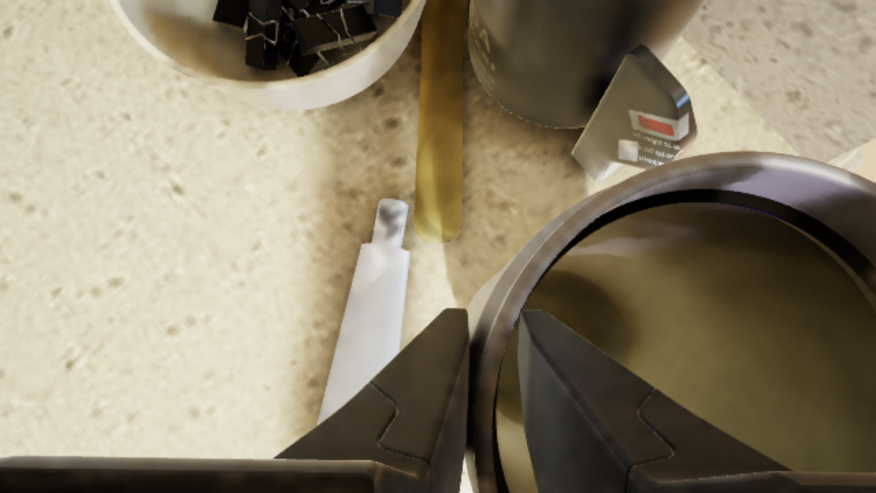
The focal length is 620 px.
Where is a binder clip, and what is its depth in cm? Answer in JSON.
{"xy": [349, 19], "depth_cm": 32.8}
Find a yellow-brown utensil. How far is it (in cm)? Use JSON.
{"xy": [433, 134], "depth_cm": 33.8}
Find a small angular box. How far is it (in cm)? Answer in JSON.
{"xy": [641, 117], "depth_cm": 24.6}
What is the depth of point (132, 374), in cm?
32.6
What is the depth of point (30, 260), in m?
0.337
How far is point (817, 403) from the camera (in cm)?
13.1
